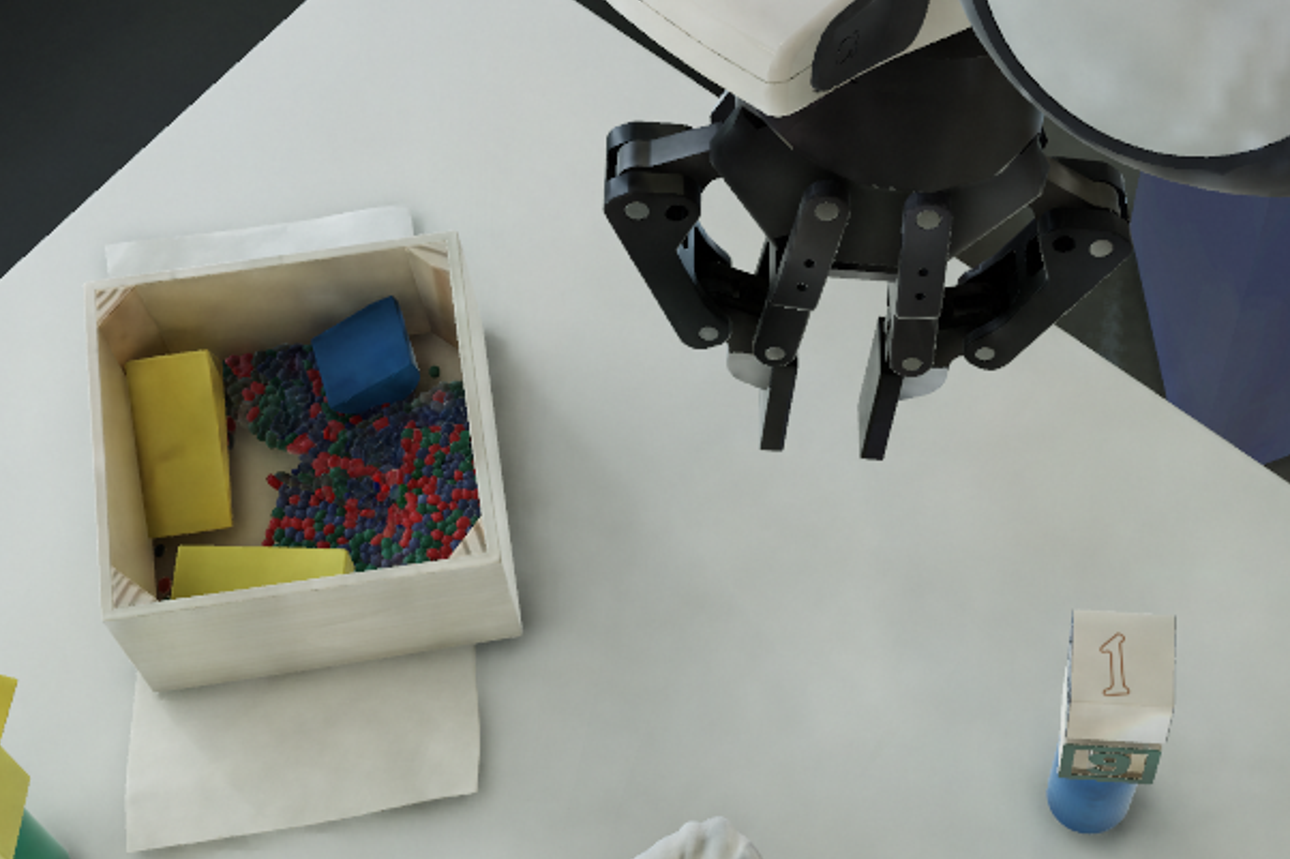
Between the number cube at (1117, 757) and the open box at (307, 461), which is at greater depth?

open box

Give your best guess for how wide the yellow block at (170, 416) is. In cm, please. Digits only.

3.2

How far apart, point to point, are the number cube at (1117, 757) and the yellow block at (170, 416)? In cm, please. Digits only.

36.0

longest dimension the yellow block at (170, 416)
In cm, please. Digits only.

6.5

